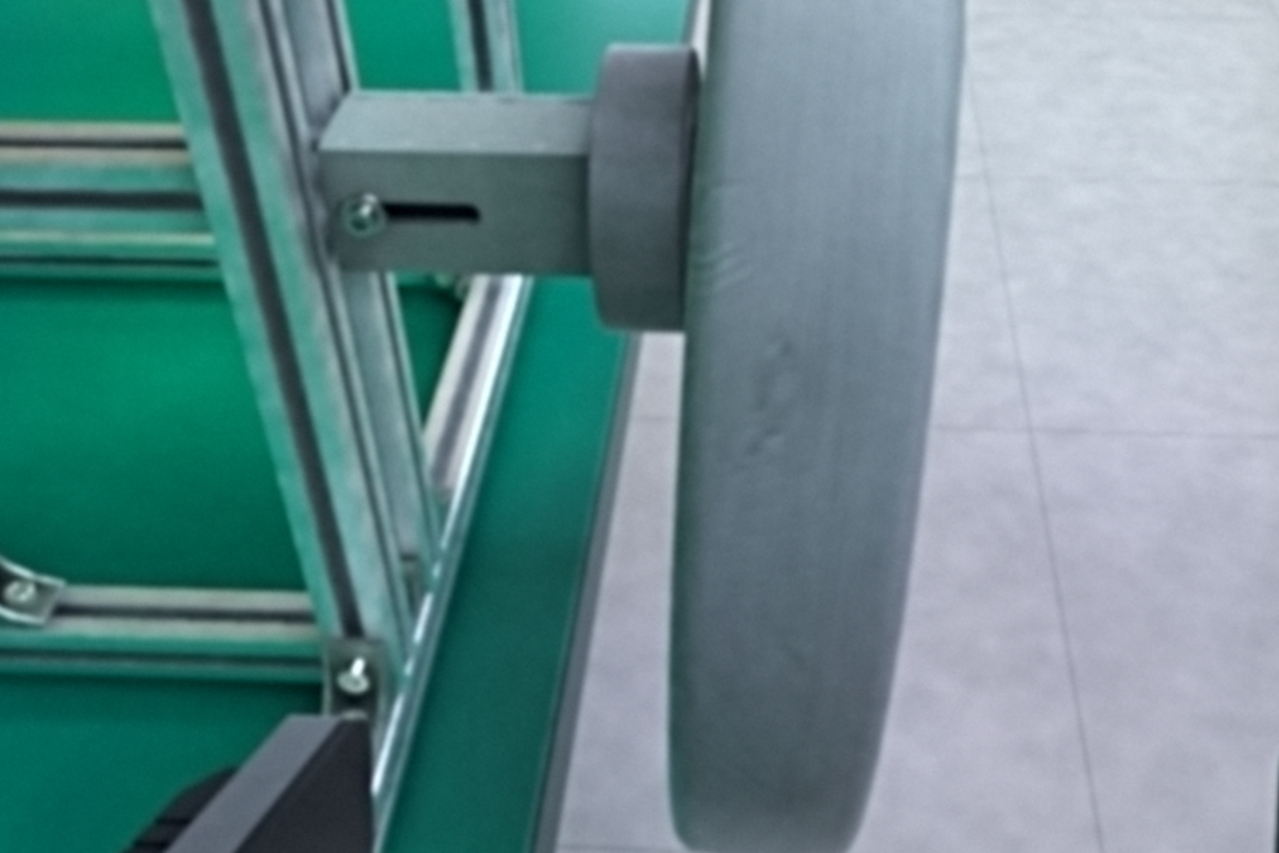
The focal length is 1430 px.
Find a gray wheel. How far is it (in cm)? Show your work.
Location: (751, 660)
Endpoints: (690, 232), (948, 254)
Size in pixels = √((948 − 690)² + (254 − 232)²) = 259 px
Actual size ≈ 3.6 cm
Distance = focal length × actual size / size in pixels = 1430 × 3.6 / 259 = 19.9 cm
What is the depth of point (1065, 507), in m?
1.663
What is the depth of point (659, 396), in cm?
182.9
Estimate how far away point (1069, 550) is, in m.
1.609
